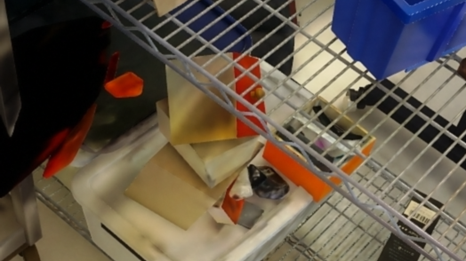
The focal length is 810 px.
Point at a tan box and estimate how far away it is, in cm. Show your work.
Position in the image: (169, 177)
Edges: (129, 186), (259, 185)
Apparent span = √((259 − 129)² + (186 − 185)²) = 130 px
Real span ≈ 21.8 cm
Distance = focal length × real span ÷ apparent span = 810 × 21.8 ÷ 130 = 135.8 cm
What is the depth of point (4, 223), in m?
1.429
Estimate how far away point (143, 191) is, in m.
1.309
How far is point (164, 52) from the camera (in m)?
1.467
